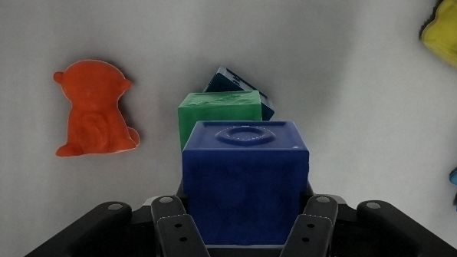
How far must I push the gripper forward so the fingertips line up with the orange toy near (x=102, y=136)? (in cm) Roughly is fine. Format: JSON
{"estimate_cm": 12}
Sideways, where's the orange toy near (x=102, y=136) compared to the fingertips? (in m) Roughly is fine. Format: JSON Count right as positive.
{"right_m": -0.12}
